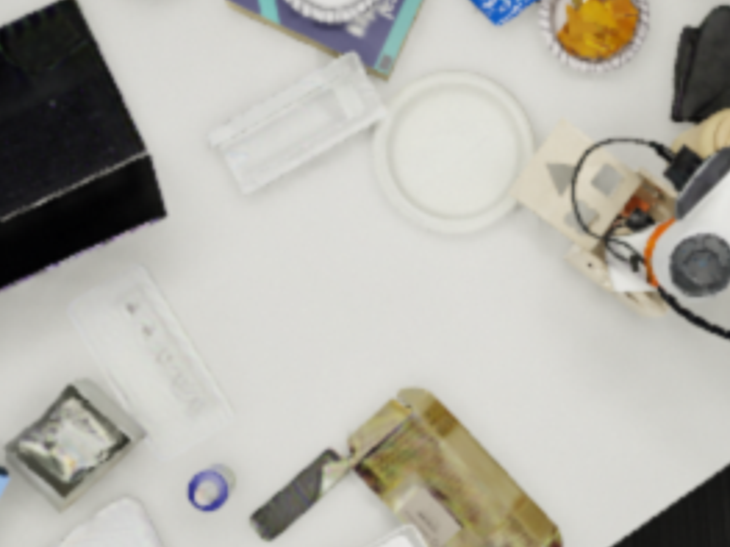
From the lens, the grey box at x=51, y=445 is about 1.85 metres away.
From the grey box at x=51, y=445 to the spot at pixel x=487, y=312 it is 0.60 metres.
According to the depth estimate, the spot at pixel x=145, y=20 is 2.02 metres from the camera.
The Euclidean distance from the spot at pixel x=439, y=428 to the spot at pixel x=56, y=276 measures 0.56 metres.
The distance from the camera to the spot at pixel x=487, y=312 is 2.01 metres.
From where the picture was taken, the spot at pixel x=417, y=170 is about 2.01 metres away.
